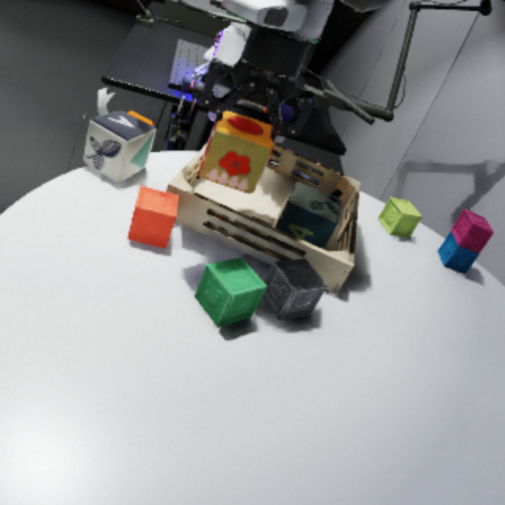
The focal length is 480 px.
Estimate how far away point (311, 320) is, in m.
0.618
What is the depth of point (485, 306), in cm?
80.9
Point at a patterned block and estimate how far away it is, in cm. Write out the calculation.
Position in the image: (237, 159)
Edges: (226, 186), (249, 117)
Apparent size = √((249 - 226)² + (186 - 117)²) = 73 px
Physical size ≈ 10.2 cm
Distance from the camera = focal length · physical size / apparent size = 480 · 10.2 / 73 = 67.1 cm
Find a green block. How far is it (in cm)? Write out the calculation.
Position in the image: (232, 301)
Edges: (204, 309), (254, 272)
Apparent size = √((254 - 204)² + (309 - 272)²) = 62 px
Physical size ≈ 7.4 cm
Distance from the camera = focal length · physical size / apparent size = 480 · 7.4 / 62 = 57.3 cm
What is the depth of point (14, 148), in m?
1.995
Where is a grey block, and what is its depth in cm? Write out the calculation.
Position in the image: (305, 292)
Edges: (292, 260), (297, 316)
Apparent size = √((297 - 292)² + (316 - 260)²) = 56 px
Physical size ≈ 7.3 cm
Distance from the camera = focal length · physical size / apparent size = 480 · 7.3 / 56 = 62.6 cm
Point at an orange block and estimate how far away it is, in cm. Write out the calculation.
Position in the image: (154, 220)
Edges: (147, 244), (160, 191)
Apparent size = √((160 - 147)² + (244 - 191)²) = 55 px
Physical size ≈ 7.3 cm
Distance from the camera = focal length · physical size / apparent size = 480 · 7.3 / 55 = 63.7 cm
